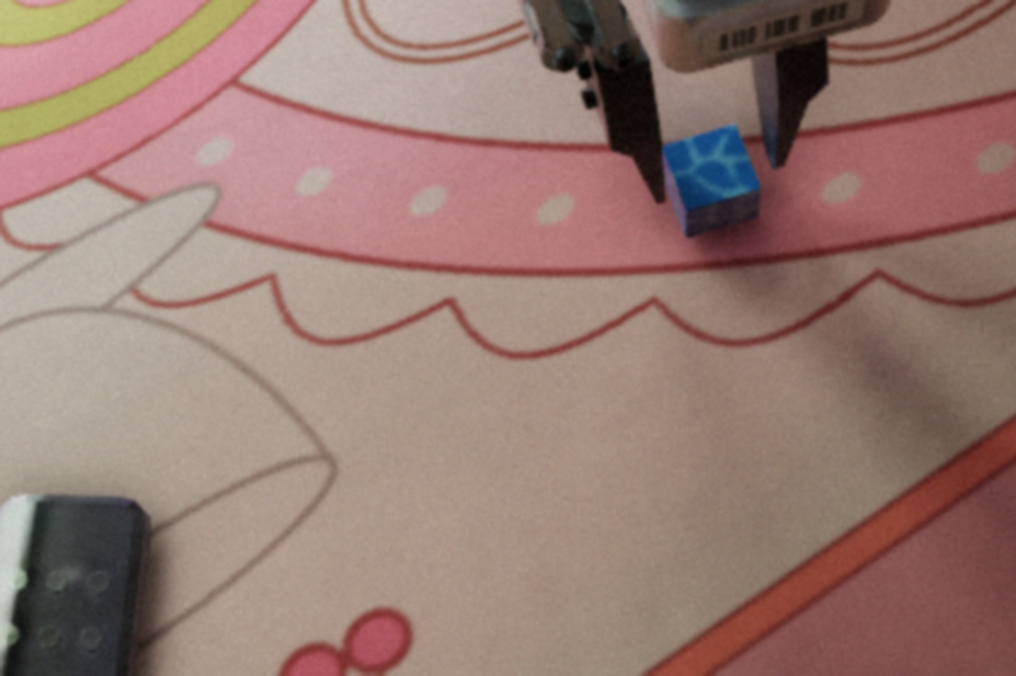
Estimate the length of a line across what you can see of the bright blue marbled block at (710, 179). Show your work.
Physical size ~ 2.6 cm
Endpoints: (697, 136), (725, 227)
Size in pixels = sqrt((725 - 697)**2 + (227 - 136)**2) = 95 px
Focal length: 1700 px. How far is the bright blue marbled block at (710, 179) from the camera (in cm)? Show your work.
Depth = focal length * physical size / size in pixels = 1700 * 2.6 / 95 = 46.5 cm
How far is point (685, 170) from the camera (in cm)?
43.5
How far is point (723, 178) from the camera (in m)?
0.43
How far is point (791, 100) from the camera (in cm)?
40.7
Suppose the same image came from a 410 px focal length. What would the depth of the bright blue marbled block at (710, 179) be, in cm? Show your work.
Depth = focal length * physical size / size in pixels = 410 * 2.6 / 95 = 11.2 cm
